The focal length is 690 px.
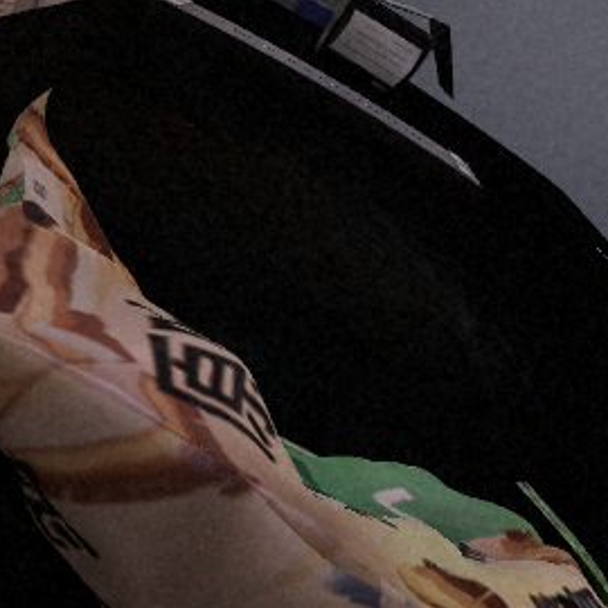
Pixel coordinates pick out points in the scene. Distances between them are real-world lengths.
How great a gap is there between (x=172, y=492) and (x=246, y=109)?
1.108 ft

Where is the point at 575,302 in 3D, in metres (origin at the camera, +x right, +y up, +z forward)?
(0.197, 0.003, 0.474)

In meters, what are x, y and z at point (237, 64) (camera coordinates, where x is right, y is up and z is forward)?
(-0.042, 0.167, 0.459)

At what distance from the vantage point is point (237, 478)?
6.6 centimetres

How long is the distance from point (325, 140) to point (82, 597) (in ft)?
1.168

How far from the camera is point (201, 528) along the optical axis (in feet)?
0.219

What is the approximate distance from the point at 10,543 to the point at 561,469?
0.200m

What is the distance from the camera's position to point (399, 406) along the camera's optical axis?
7.92 inches

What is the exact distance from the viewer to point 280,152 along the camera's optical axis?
0.342 meters

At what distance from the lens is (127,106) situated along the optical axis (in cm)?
27.6

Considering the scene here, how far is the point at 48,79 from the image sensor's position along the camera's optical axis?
0.250 m

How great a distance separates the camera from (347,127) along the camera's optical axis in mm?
476

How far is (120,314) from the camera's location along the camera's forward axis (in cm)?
7.8

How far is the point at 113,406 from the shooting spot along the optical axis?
0.064 metres

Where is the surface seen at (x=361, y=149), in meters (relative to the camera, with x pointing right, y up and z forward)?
(0.040, 0.103, 0.453)
